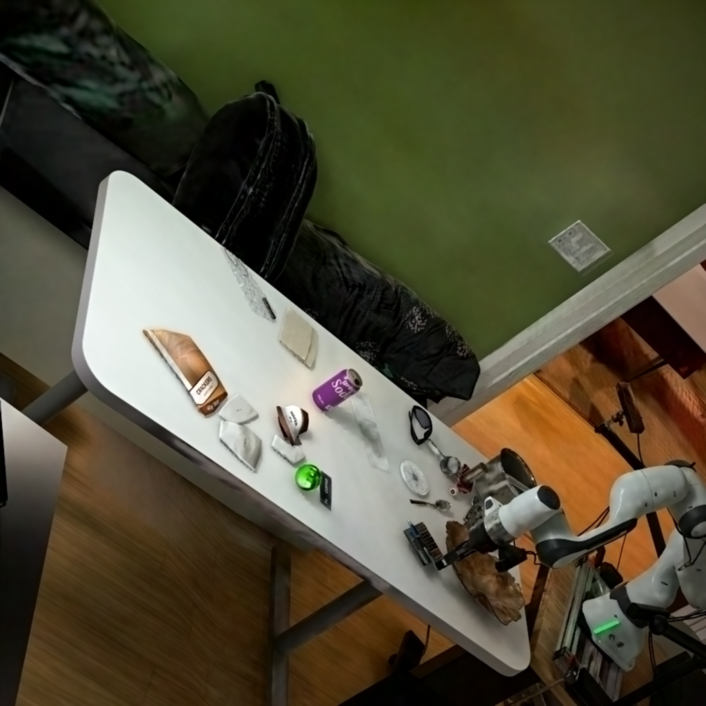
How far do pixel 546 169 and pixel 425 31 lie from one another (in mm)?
585

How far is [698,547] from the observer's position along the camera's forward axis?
13.712 feet

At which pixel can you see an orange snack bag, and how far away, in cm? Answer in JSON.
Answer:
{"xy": [174, 349], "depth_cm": 365.1}

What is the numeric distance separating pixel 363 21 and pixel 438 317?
0.981 metres

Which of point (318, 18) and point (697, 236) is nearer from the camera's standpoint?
point (318, 18)

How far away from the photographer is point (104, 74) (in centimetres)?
424.5

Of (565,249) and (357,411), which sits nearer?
(357,411)

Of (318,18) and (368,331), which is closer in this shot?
(318,18)

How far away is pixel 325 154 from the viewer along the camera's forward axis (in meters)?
4.654

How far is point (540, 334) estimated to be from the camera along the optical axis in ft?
16.460

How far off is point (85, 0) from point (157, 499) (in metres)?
1.411

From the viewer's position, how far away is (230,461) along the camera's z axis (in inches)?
141.91

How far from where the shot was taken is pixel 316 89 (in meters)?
4.519

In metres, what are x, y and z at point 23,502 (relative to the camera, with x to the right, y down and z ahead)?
(-0.561, 0.254, 2.733)

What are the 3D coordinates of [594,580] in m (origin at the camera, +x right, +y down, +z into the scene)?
(0.704, 0.664, 4.682)

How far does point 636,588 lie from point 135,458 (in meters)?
1.459

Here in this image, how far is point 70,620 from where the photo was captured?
404.5cm

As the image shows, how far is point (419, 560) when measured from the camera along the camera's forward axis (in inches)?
158.37

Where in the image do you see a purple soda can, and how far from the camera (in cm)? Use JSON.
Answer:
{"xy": [324, 402], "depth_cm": 402.6}
